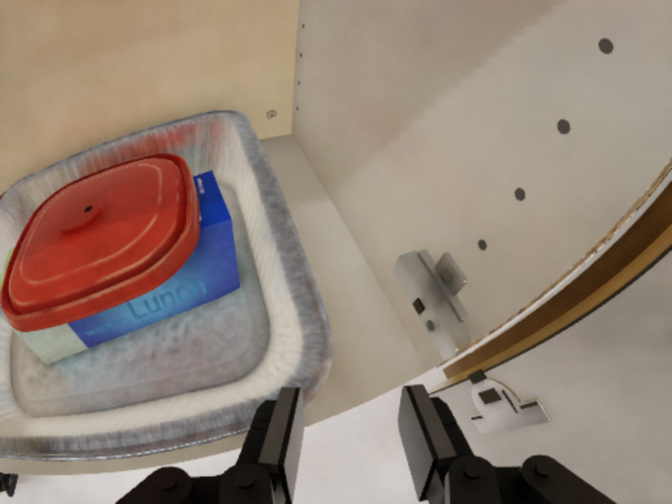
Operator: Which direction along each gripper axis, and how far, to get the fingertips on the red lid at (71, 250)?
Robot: The hand-frame displacement from the fingertips to the red lid at (71, 250) is 16.2cm to the left, 5.1cm up and 4.2cm forward.
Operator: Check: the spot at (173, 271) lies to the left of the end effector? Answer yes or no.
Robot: yes
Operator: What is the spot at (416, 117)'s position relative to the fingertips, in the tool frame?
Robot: To get to the spot at (416, 117): 3.5cm to the right, 11.6cm up and 6.6cm forward.
